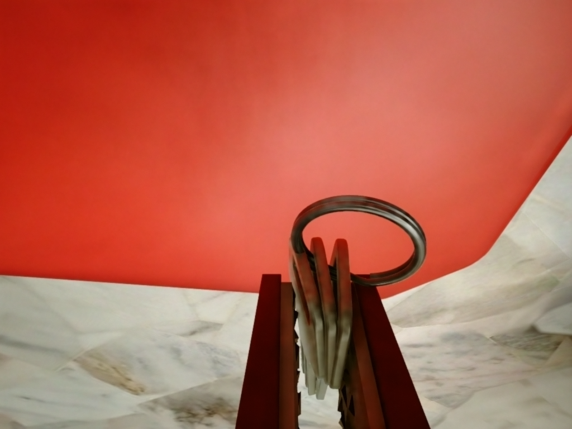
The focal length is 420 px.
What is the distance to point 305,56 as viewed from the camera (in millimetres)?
104

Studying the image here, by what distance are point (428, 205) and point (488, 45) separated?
0.054 meters

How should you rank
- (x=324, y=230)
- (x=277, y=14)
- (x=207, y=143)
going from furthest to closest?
1. (x=324, y=230)
2. (x=207, y=143)
3. (x=277, y=14)

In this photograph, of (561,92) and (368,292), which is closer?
(368,292)

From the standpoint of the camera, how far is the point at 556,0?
3.74 inches

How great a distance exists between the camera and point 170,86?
0.360 ft

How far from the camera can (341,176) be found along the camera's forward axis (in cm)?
13.1

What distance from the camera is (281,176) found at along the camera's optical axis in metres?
0.131

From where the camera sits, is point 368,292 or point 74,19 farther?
point 74,19

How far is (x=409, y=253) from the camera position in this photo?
15.7 cm

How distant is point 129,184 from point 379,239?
0.289 feet

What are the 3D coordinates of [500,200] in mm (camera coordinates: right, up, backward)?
(71, 5, -138)

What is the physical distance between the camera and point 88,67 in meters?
0.106

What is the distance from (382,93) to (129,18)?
0.214ft

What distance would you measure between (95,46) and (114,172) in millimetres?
40

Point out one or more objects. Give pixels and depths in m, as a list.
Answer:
- small keys (308, 272): 0.064 m

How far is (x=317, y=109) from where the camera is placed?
11.4 cm

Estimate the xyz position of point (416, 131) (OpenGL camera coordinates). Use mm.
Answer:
(37, 24, -119)
